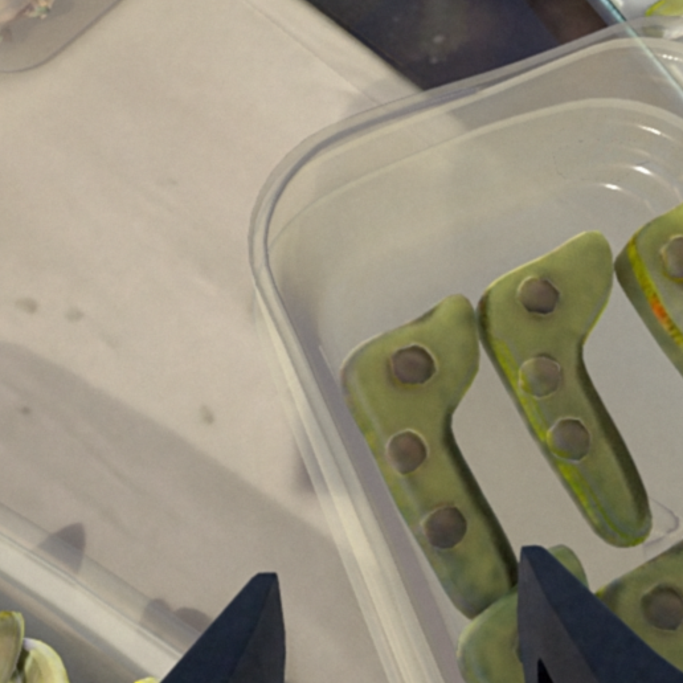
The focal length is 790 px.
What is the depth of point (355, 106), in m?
0.255
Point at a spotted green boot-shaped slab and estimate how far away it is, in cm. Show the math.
Location: (542, 334)
Edges: (539, 257), (578, 510)
Size in pixels = sqrt((578 - 539)^2 + (510 - 257)^2) = 256 px
Actual size ≈ 5.9 cm
Distance from the camera = focal length * actual size / size in pixels = 790 * 5.9 / 256 = 18.2 cm
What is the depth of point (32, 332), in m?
0.227
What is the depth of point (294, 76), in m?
0.259
